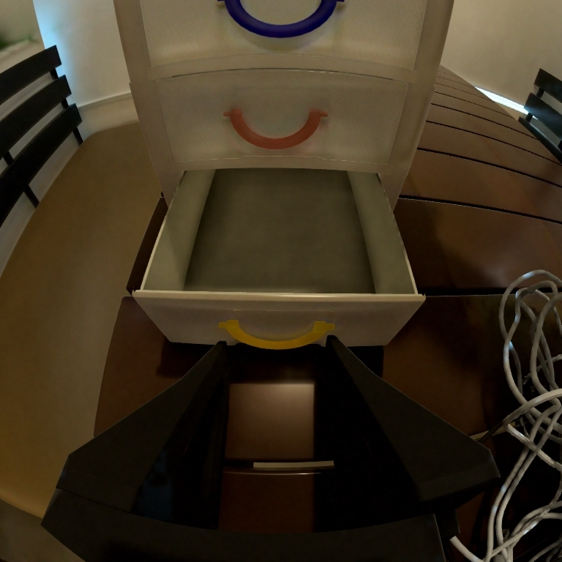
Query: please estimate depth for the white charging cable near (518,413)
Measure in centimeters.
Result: 6.4
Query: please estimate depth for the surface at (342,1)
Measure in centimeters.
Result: 6.1
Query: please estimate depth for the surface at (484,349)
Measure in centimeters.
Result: 12.8
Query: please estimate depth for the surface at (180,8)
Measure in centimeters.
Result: 6.3
